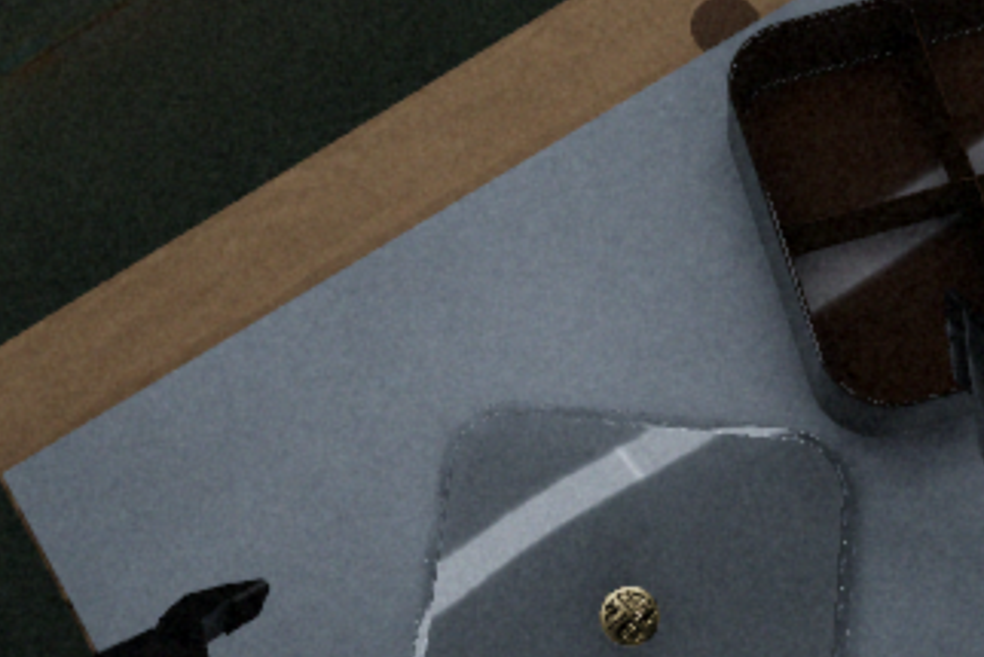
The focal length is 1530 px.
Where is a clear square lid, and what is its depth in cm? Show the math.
Location: (670, 566)
Opposite edges: (415, 608), (846, 656)
Size in the image = √((846 − 415)² + (656 − 608)²) = 434 px
Physical size ≈ 25.1 cm
Depth = focal length × physical size ÷ size in the image = 1530 × 25.1 ÷ 434 = 88.5 cm
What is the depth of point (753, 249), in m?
0.97
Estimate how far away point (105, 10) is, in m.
1.72
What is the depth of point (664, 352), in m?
0.95
